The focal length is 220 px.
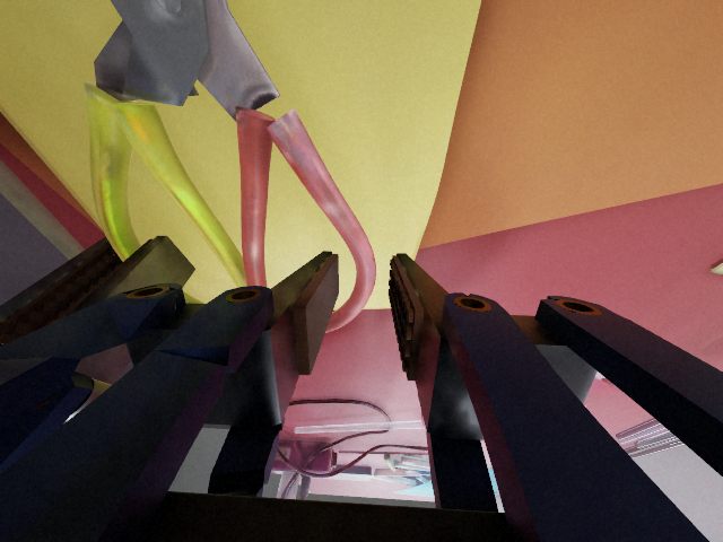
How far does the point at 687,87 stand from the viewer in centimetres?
6.8

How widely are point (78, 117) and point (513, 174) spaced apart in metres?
0.16

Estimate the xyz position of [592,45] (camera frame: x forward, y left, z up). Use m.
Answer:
(0.064, -0.068, 0.066)

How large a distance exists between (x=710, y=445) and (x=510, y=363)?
0.01 m

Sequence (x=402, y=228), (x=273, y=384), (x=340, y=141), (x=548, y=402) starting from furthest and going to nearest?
(x=402, y=228)
(x=340, y=141)
(x=273, y=384)
(x=548, y=402)

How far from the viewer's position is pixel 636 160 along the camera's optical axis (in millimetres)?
82

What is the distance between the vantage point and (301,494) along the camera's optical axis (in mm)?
320

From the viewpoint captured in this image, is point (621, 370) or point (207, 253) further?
point (207, 253)

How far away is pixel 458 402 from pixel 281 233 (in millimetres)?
91

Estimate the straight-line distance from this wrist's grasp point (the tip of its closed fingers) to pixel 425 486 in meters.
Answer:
0.65

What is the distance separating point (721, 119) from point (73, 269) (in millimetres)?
236

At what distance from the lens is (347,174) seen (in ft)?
0.26

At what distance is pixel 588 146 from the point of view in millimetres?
80

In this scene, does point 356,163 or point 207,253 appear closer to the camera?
point 356,163

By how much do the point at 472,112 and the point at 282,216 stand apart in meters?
0.08

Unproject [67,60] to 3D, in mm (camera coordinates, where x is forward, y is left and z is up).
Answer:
(62, 84, 60)

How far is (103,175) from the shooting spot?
0.229ft

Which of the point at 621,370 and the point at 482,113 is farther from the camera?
the point at 482,113

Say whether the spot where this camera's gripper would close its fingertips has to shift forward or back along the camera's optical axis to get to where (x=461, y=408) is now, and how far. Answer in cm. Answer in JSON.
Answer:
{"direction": "back", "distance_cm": 6.1}

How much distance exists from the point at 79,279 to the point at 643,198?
22.7cm

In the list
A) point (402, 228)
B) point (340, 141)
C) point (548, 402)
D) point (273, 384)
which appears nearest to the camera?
point (548, 402)

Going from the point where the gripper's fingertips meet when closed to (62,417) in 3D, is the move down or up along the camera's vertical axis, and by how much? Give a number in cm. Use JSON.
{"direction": "down", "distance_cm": 2.9}

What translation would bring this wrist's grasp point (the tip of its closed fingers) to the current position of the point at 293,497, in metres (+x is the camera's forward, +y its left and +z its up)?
(0.214, 0.100, -0.327)

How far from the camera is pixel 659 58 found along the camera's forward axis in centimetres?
6.5

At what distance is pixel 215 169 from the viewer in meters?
0.08

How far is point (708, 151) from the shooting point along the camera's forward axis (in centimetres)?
7.9

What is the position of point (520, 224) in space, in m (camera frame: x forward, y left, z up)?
(0.100, -0.073, 0.022)
